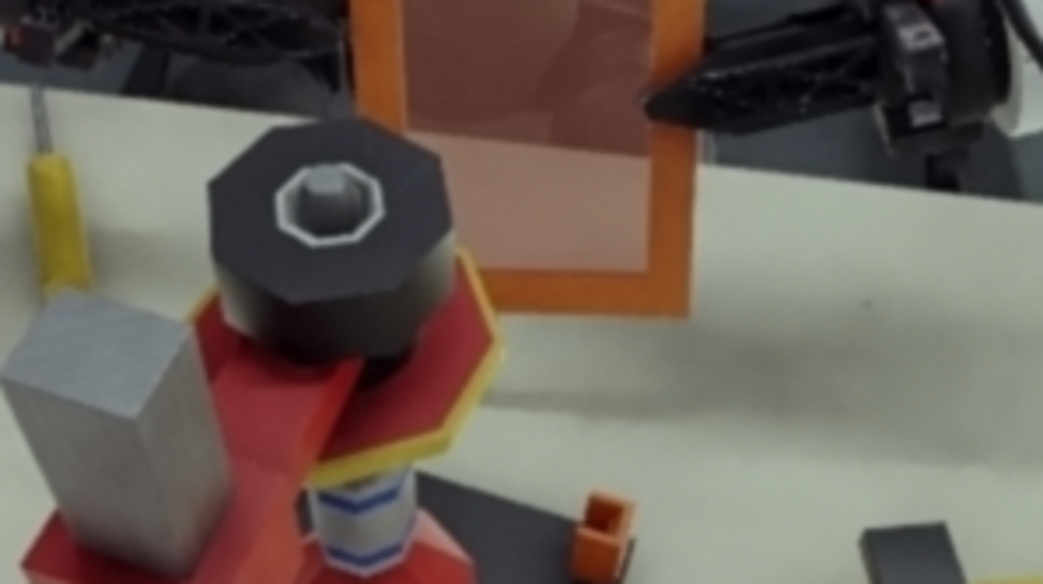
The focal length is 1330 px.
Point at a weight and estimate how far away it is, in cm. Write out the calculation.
Location: (400, 176)
Opposite edges: (210, 258), (454, 223)
Size in pixels = √((454 − 210)² + (258 − 223)²) = 246 px
Actual size ≈ 4.4 cm
Distance from the camera = focal length × actual size / size in pixels = 1330 × 4.4 / 246 = 23.8 cm
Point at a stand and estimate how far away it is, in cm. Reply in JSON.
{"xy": [138, 487], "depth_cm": 18.2}
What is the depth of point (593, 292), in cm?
45.0
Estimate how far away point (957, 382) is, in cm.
50.2
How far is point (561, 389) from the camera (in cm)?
49.1
